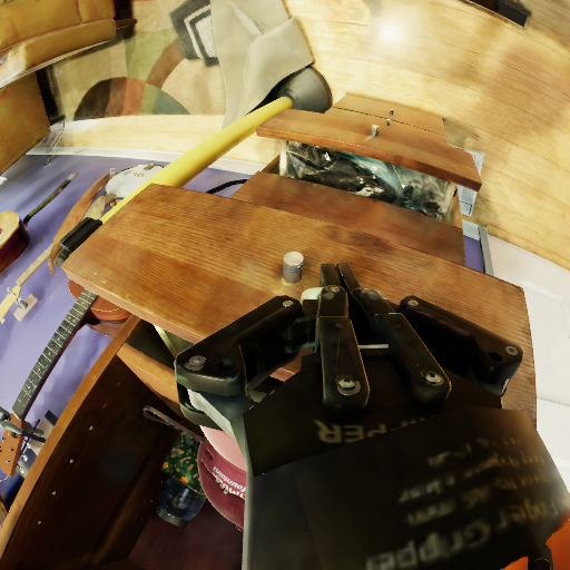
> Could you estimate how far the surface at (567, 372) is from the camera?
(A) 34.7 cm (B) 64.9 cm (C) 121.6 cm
(B) 64.9 cm
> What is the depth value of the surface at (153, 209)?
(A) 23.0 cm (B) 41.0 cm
(A) 23.0 cm
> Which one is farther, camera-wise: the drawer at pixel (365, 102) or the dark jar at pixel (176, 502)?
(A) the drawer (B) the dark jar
(A) the drawer
